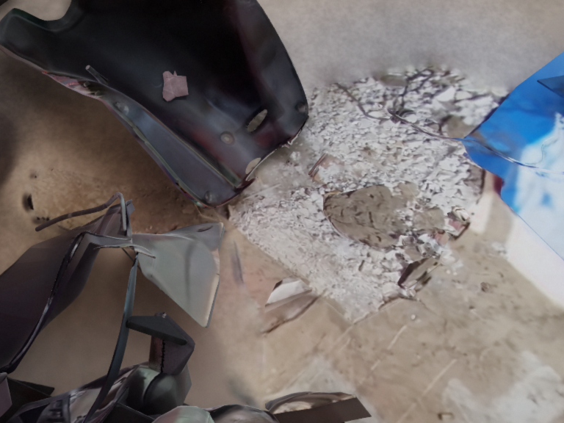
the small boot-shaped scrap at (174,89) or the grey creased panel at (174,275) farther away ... the small boot-shaped scrap
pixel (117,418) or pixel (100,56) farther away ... pixel (100,56)
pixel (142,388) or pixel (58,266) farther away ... pixel (58,266)
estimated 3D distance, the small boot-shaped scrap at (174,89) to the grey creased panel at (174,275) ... 0.50 m
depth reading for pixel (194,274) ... 1.77 m
